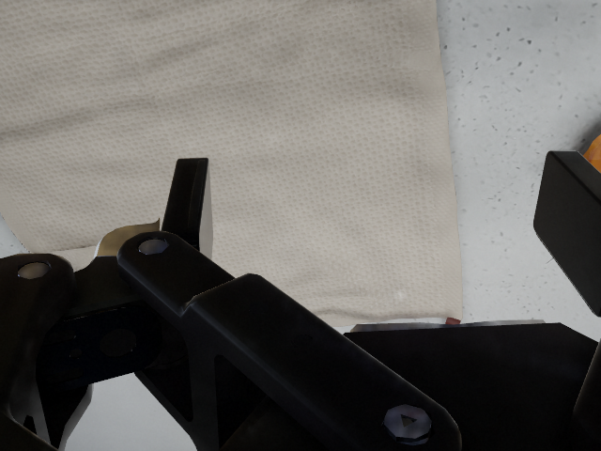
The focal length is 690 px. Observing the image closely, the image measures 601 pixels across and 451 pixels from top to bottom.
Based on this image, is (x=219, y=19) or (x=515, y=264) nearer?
(x=219, y=19)

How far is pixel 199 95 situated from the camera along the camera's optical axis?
46.6cm

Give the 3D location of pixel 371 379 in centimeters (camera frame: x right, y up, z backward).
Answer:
(0.8, -1.8, -8.1)

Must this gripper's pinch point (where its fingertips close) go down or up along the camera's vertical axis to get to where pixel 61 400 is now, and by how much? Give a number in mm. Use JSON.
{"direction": "down", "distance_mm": 42}

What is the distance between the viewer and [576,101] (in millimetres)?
447

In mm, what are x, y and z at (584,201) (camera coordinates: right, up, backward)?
(58, 5, -142)

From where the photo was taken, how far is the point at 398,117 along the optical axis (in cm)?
46.2

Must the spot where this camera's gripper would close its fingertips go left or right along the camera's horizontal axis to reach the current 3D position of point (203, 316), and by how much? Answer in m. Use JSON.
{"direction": "left", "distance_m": 0.031}

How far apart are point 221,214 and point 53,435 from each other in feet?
1.371

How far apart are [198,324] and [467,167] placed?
0.413 m

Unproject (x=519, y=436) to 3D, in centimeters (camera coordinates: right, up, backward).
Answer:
(2.6, -2.5, -8.2)

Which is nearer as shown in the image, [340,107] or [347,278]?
[340,107]

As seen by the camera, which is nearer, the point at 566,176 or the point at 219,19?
the point at 566,176

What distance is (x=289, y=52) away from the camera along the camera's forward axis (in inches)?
17.39

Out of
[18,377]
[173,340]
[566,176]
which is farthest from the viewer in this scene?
[566,176]

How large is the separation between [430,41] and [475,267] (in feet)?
0.619

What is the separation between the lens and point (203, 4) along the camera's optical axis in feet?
1.410

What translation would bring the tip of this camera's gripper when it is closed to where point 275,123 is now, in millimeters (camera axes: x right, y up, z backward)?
(-34, 57, -301)

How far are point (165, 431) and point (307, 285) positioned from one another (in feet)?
0.839

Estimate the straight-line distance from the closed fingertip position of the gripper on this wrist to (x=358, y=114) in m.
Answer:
0.298

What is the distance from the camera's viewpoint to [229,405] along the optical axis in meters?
0.101

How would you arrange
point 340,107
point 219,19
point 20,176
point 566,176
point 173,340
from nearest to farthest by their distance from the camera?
point 173,340 < point 566,176 < point 219,19 < point 340,107 < point 20,176

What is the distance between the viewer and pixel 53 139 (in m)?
0.499

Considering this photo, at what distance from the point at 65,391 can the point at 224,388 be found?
0.108ft

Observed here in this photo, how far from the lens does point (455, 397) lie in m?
0.088

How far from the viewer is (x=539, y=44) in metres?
0.427

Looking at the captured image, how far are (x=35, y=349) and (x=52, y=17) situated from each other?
397mm
